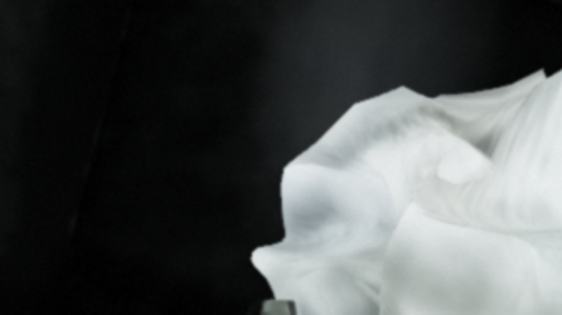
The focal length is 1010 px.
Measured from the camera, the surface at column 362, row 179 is 15.6 cm away.
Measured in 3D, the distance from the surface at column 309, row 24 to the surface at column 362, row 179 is 12.3 cm.
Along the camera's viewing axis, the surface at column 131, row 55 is 27.4 cm out.
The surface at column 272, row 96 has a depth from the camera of 27.7 cm.
